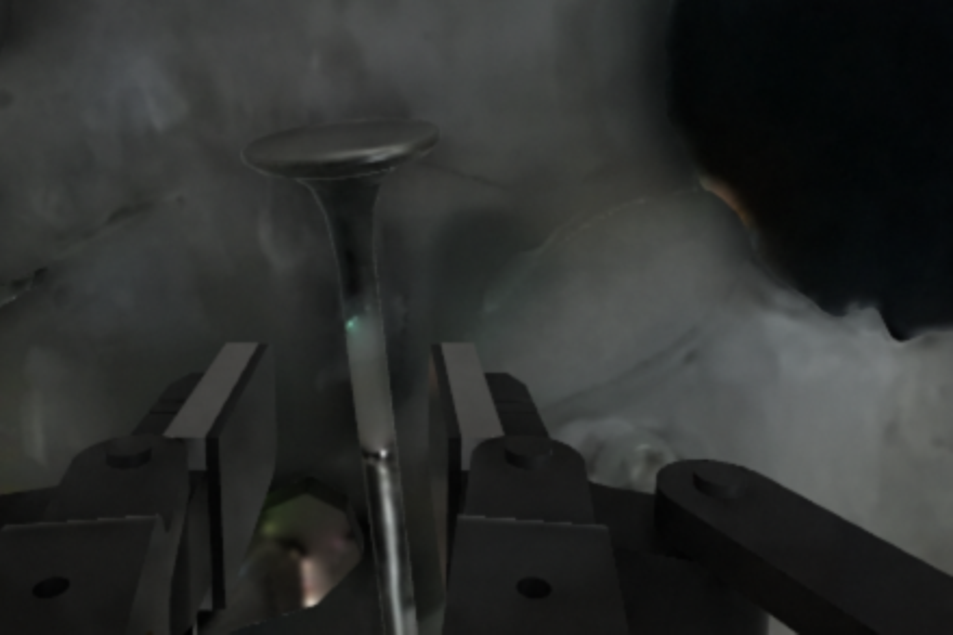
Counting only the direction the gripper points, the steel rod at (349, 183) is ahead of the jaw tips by 4 cm.
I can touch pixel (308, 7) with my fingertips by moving 1 cm to the left, 7 cm up and 7 cm forward.
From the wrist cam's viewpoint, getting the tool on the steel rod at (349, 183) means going up.
